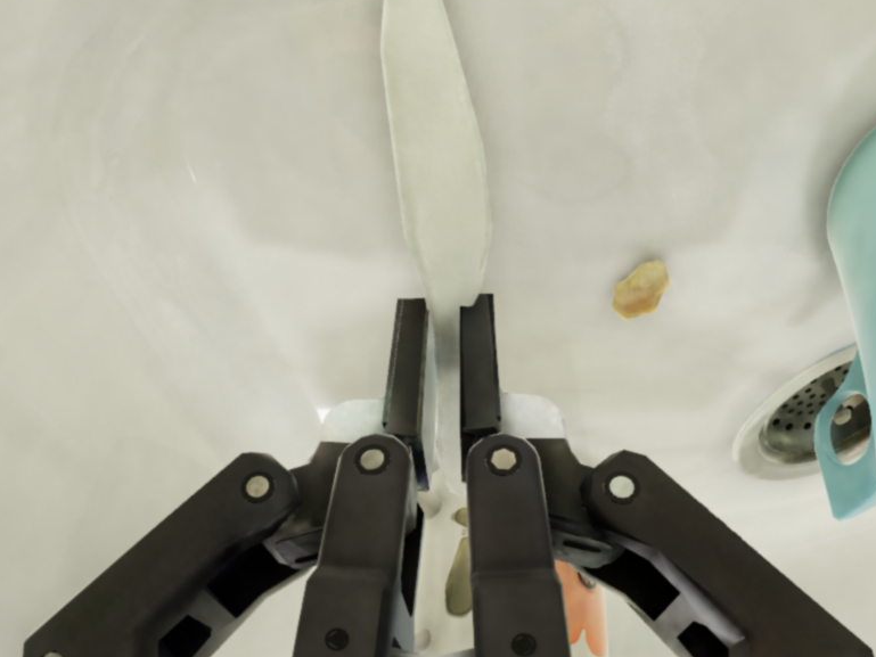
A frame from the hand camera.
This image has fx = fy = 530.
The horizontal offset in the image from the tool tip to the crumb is 0.05 metres to the right.
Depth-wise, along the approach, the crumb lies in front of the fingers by 0.02 metres.
